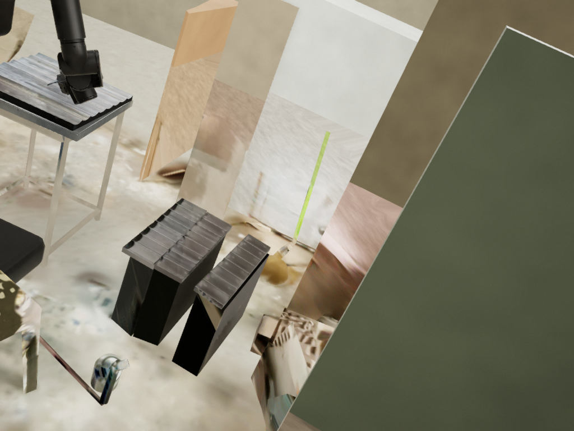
Prompt: The black cabinet at (198,253): more than 4 feet from the lens or not? Write 1 for yes and 0 for no.
Response: 1

Prompt: Please determine whether the surface at (214,98) is closer to the camera than the spattered stool at (14,308). Write 1 for yes and 0 for no.
Response: 0

Prompt: The black box at (203,320) — depth? No need to be exact. Say it as you would aloud.
Response: seven feet

Prompt: Which is nearer in depth, the broom at (271,273) or the beige frame stand at (56,184)?
Response: the beige frame stand

Prompt: Order the surface at (432,266) and the silver spray gun at (100,379) by distance to the camera: which is closest?
Response: the surface at (432,266)

